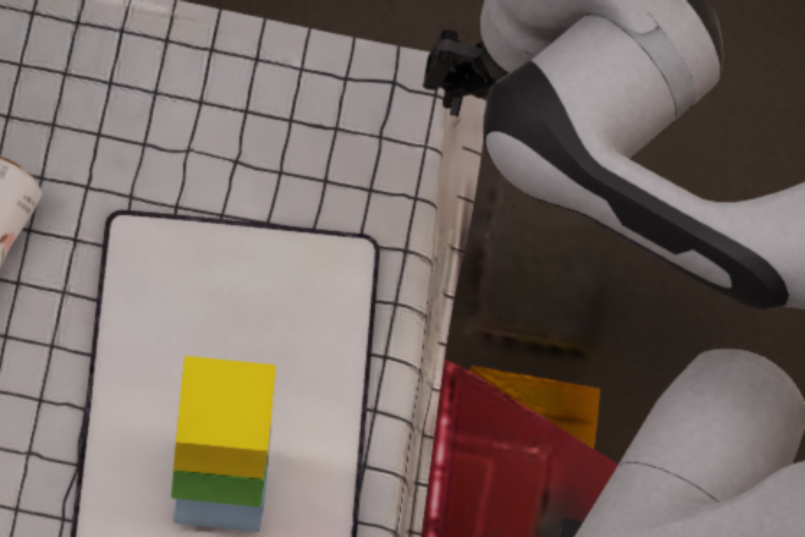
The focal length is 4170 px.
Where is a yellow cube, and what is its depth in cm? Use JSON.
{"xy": [221, 417], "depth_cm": 317.2}
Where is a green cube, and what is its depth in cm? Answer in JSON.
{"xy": [248, 494], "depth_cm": 326.7}
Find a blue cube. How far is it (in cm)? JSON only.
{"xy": [240, 517], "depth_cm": 332.8}
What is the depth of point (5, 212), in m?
3.382
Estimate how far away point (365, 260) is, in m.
3.443
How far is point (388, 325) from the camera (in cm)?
343.0
